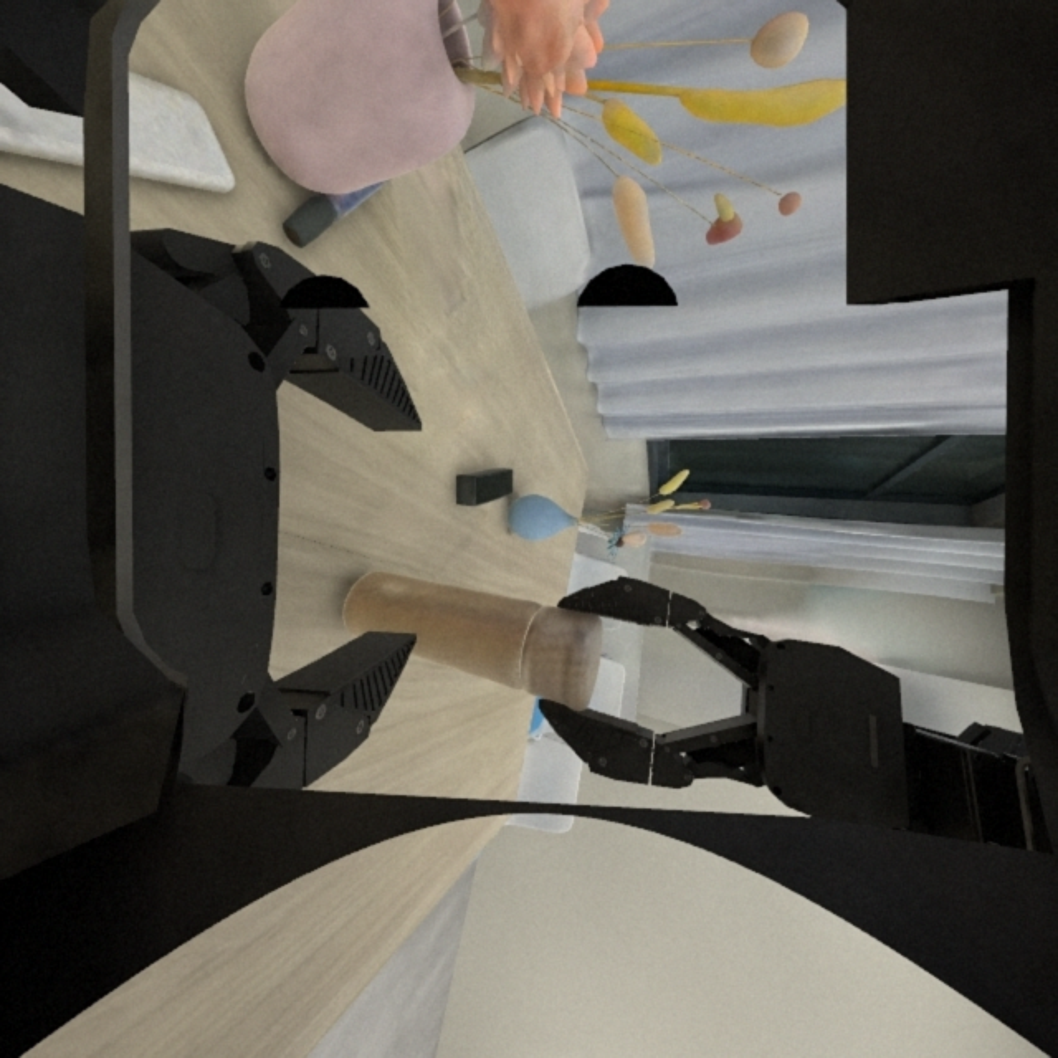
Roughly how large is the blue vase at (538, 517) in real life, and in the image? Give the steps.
True span ~ 11.7 cm
Endpoints: (507, 517), (573, 517)
Span in pixels = 573 - 507 = 66 px
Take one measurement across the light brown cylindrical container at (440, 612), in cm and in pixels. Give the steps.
True span ~ 6.0 cm
Endpoints: (429, 661), (447, 585)
Span in pixels = sqrt((447 - 429)**2 + (661 - 585)**2) = 78 px
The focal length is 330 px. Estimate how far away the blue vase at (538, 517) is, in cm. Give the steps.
Depth = focal length * true span / span in pixels = 330 * 11.7 / 66 = 58.5 cm
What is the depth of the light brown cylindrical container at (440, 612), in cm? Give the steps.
Depth = focal length * true span / span in pixels = 330 * 6.0 / 78 = 25.4 cm
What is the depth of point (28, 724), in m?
0.014
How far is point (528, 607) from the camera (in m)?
0.242
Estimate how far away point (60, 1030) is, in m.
0.185
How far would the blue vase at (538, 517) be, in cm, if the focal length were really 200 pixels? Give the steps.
Depth = focal length * true span / span in pixels = 200 * 11.7 / 66 = 35.5 cm
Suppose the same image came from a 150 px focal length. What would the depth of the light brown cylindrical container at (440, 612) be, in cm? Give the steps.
Depth = focal length * true span / span in pixels = 150 * 6.0 / 78 = 11.5 cm
